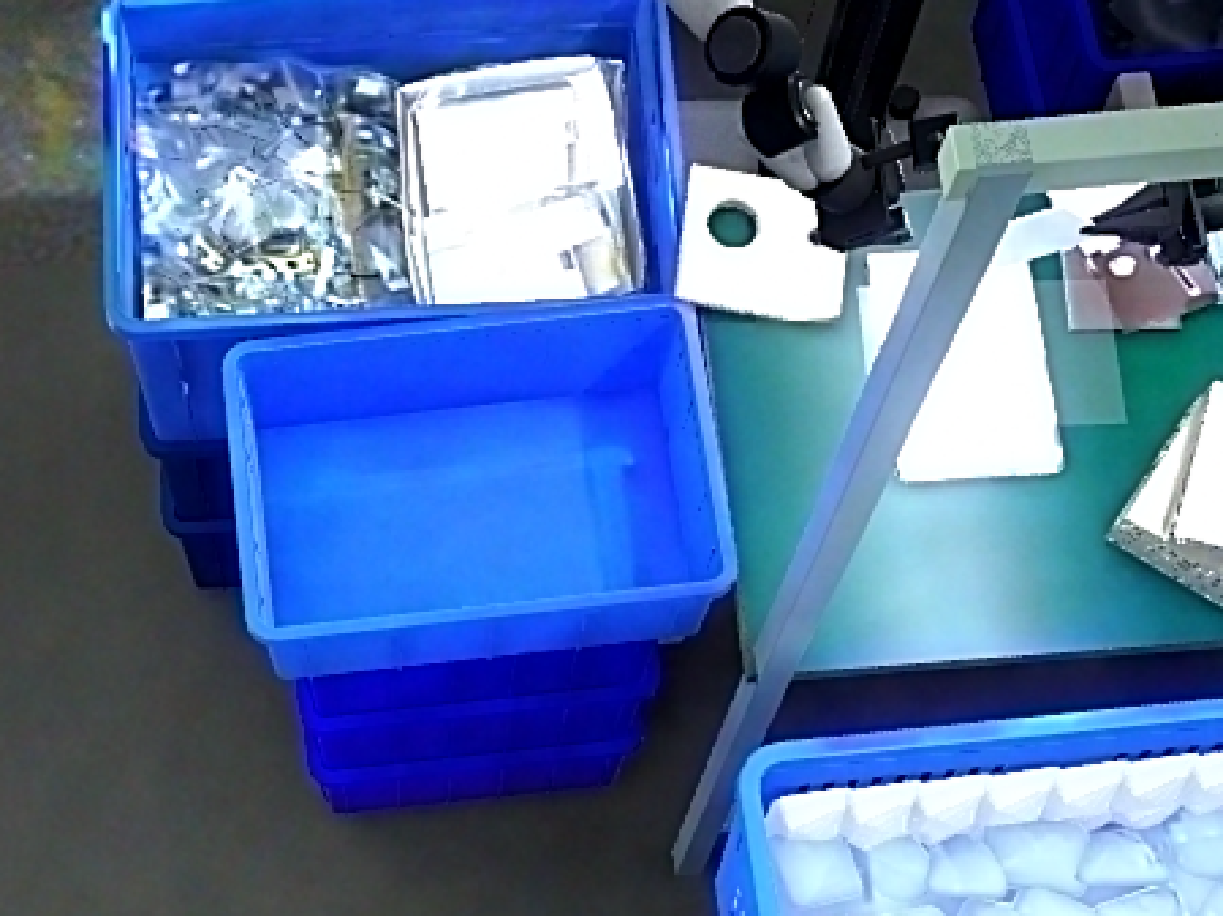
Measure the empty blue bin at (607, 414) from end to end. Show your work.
Physical size: about 48.8 cm
Edges: (236, 515), (719, 462)
Apparent size = sqrt((719 - 236)^2 + (515 - 462)^2) = 486 px
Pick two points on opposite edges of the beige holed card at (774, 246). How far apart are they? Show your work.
Physical size: about 16.7 cm
Edges: (685, 230), (844, 259)
Apparent size = sqrt((844 - 685)^2 + (259 - 230)^2) = 162 px
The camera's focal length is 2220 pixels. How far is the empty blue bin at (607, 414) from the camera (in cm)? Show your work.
Depth = focal length * physical size / apparent size = 2220 * 48.8 / 486 = 222.9 cm
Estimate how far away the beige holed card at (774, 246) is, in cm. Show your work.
Depth = focal length * physical size / apparent size = 2220 * 16.7 / 162 = 228.9 cm
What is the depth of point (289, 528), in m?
2.404
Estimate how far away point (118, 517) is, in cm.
309.4
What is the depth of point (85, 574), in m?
3.068
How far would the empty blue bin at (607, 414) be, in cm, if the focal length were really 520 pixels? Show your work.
Depth = focal length * physical size / apparent size = 520 * 48.8 / 486 = 52.2 cm
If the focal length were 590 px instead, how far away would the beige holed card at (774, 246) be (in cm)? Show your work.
Depth = focal length * physical size / apparent size = 590 * 16.7 / 162 = 60.8 cm
